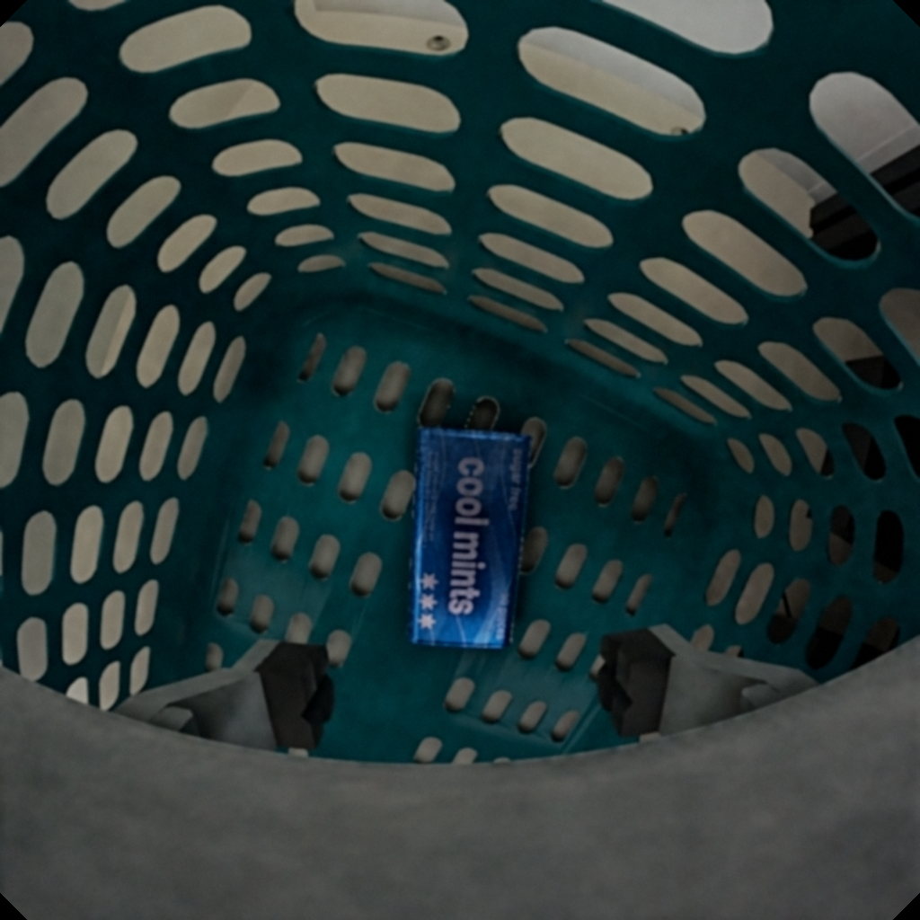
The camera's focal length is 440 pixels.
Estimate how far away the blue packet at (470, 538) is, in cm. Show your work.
Actual size ≈ 3.8 cm
Edge pixels: (411, 535), (521, 542)
Size in pixels = √((521 - 411)² + (542 - 535)²) = 110 px
Distance = focal length × actual size / size in pixels = 440 × 3.8 / 110 = 15.2 cm
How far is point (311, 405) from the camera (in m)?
0.159
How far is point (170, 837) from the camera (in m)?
0.020
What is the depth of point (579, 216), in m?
0.162
